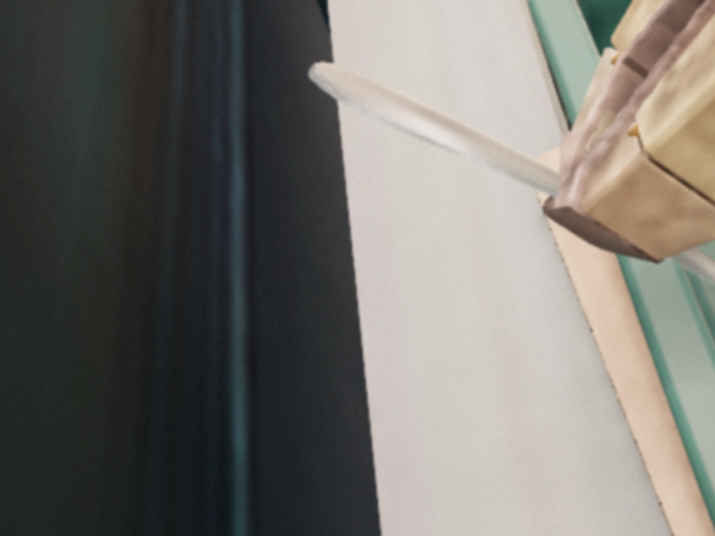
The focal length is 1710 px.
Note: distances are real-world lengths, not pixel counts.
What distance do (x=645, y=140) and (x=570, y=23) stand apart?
0.800ft

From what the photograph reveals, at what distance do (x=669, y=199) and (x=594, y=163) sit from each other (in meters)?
0.018

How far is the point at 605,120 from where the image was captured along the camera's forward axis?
0.360m

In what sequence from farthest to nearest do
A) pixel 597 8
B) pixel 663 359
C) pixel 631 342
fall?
pixel 597 8 → pixel 631 342 → pixel 663 359

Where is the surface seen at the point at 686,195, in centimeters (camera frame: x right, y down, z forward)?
(6.5, -1.4, 33.9)

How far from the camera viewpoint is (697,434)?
39.6 centimetres

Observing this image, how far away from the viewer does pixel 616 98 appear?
35.9cm

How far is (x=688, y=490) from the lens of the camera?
0.487 metres

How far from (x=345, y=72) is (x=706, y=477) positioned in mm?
124

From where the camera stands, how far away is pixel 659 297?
1.444 ft

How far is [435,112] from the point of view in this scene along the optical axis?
0.355 meters

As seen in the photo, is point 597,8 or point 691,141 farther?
point 597,8

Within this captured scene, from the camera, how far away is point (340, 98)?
338mm

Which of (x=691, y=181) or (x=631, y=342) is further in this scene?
(x=631, y=342)

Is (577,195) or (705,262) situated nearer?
(577,195)

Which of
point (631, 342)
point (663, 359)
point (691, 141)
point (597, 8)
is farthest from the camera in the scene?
point (597, 8)

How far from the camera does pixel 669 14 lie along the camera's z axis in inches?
13.75

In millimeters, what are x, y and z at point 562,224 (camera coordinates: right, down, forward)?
(44, -9, 366)

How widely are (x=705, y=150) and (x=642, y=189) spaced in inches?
0.62

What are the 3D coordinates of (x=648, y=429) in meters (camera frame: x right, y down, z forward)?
(0.087, 0.048, 0.512)

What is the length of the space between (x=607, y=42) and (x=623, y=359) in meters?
0.132

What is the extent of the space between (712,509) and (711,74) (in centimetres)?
10.6

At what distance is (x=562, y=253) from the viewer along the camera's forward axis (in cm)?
59.8
